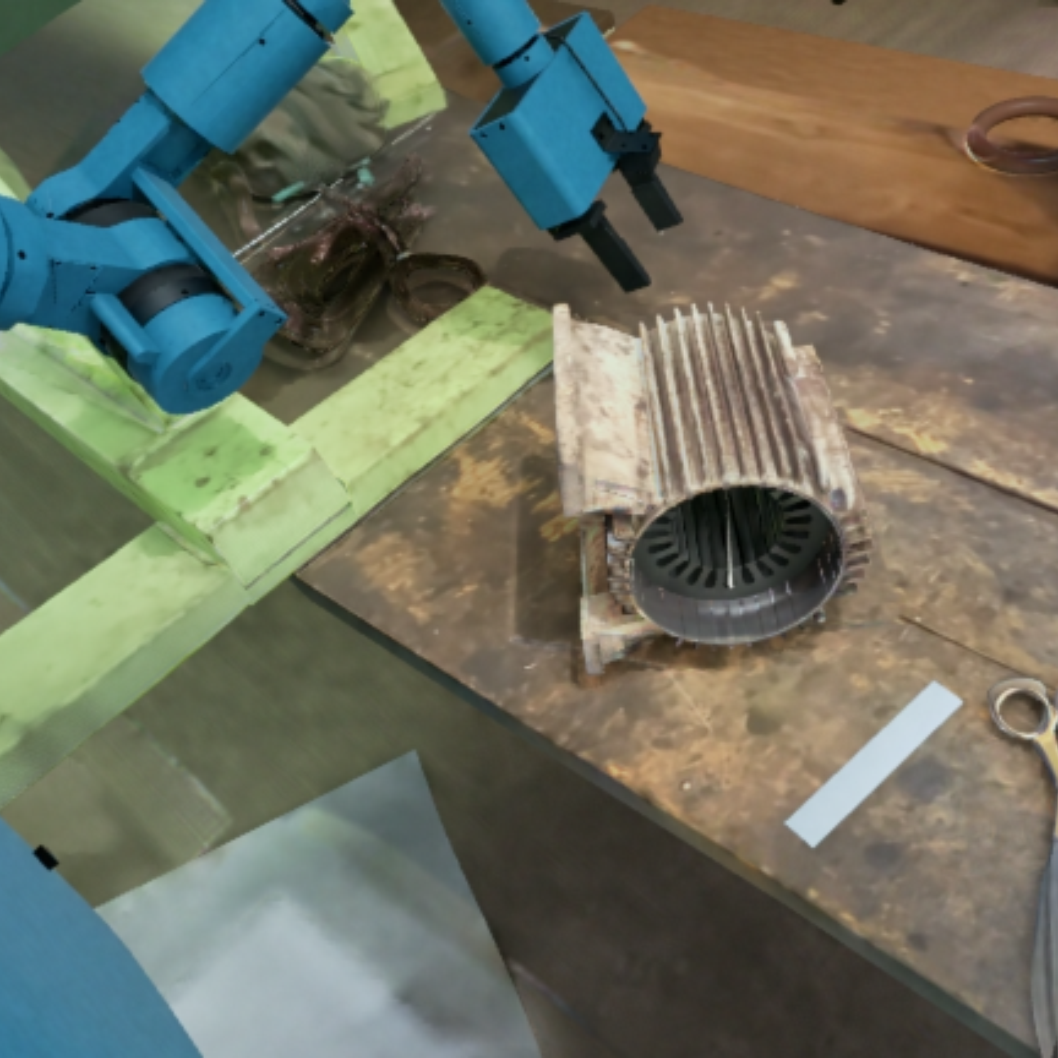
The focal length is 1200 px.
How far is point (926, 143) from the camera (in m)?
1.980
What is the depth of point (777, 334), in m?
0.816
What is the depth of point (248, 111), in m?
0.736
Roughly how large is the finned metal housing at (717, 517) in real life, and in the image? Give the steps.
Physical span ≈ 22.2 cm
Edge pixels: (688, 316), (736, 643)
Apparent span = sqrt((736 - 688)^2 + (643 - 316)^2) = 331 px
